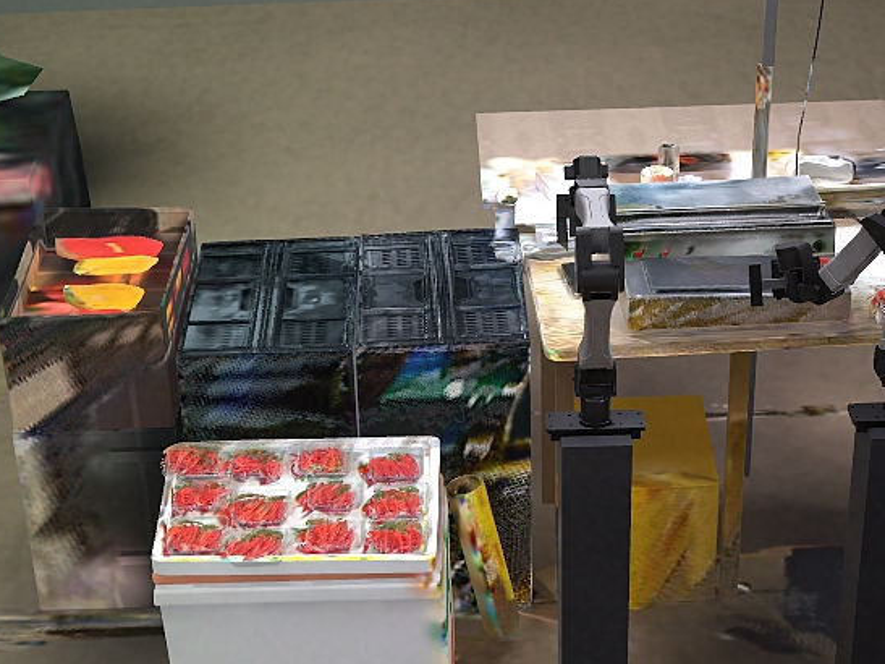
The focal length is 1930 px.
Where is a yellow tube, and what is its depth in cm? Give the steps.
Pixel: (470, 498)
Endpoints: (462, 476), (505, 636)
Size in pixels = sqrt((505 - 462)**2 + (636 - 476)**2) = 166 px
Physical size ~ 40.1 cm
Depth = focal length * physical size / size in pixels = 1930 * 40.1 / 166 = 466.2 cm
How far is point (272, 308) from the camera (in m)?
4.473
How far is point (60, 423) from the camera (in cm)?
441.7
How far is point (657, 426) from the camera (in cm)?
465.5
